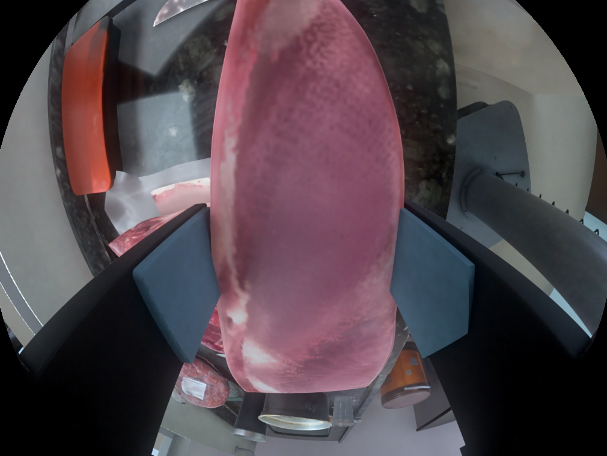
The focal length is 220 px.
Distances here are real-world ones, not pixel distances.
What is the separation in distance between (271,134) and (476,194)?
71.5 centimetres

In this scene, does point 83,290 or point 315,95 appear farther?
point 315,95

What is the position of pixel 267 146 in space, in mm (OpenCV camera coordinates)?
(-9, -20, 49)

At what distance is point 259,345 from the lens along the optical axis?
7.9cm

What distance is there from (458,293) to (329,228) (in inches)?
1.46

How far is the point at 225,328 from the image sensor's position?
0.077 meters

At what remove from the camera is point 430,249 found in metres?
0.043

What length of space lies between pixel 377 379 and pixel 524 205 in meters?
0.565

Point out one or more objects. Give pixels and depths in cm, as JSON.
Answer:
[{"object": "clear plastic tumbler", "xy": [345, 414], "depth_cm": 45.7}]

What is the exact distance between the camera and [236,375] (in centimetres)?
9.0

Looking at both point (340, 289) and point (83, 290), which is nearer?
point (83, 290)

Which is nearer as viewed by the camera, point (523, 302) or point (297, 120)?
point (523, 302)

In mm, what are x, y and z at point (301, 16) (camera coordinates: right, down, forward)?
(0, -53, 36)

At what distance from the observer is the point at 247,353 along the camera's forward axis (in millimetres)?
82

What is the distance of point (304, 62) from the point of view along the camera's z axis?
4.2cm

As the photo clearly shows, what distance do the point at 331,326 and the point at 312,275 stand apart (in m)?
0.024

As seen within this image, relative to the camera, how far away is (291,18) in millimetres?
35

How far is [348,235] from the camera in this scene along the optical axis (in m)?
0.061
